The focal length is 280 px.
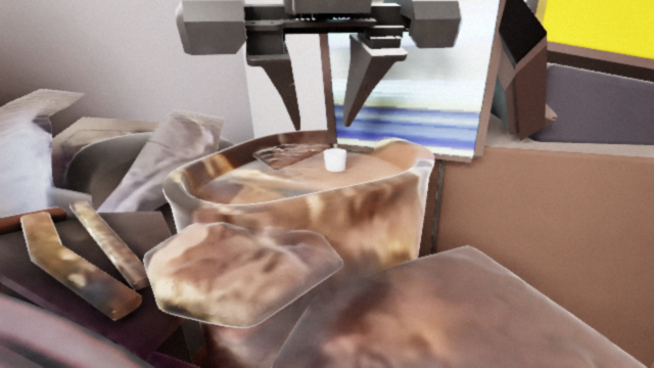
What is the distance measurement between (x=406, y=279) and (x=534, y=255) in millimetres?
217

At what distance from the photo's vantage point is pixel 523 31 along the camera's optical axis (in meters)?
0.223

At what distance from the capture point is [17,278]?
0.642ft

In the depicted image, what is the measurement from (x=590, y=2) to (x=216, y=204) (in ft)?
1.311

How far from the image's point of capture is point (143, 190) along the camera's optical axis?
16.36 inches

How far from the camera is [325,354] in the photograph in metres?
0.134

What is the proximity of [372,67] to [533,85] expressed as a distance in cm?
13.7

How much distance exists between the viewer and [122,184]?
1.332 ft

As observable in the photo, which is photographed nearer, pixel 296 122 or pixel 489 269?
pixel 489 269

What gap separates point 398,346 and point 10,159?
0.501 metres

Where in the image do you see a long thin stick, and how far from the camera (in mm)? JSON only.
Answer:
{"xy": [118, 250], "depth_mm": 228}

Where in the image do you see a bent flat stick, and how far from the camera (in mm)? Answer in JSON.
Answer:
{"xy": [84, 272], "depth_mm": 194}

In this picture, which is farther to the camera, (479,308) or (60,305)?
(60,305)

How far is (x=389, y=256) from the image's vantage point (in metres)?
0.194

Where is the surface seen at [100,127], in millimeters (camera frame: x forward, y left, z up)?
(611, 487, 122)

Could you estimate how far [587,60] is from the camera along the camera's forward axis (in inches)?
11.30

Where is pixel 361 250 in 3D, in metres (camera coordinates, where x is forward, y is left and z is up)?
(0.178, -0.021, -0.042)

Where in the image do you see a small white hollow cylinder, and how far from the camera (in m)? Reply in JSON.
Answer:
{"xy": [338, 163], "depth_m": 0.266}

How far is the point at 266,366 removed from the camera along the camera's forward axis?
20.2 cm

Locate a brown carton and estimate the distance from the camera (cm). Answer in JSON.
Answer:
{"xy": [514, 24], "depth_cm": 23.4}

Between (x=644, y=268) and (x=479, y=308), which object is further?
(x=644, y=268)
